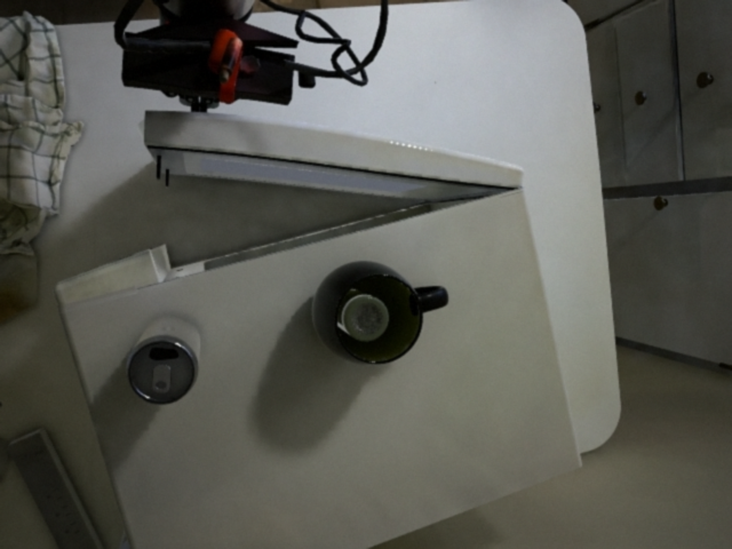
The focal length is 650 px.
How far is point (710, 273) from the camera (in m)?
1.440
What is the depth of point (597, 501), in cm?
99.8
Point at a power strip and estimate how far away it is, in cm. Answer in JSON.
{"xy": [72, 517], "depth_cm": 92.9}
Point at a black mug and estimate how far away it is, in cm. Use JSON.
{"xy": [394, 292], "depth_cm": 70.6}
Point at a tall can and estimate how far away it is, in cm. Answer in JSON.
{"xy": [154, 359], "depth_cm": 53.2}
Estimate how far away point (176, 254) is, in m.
0.966
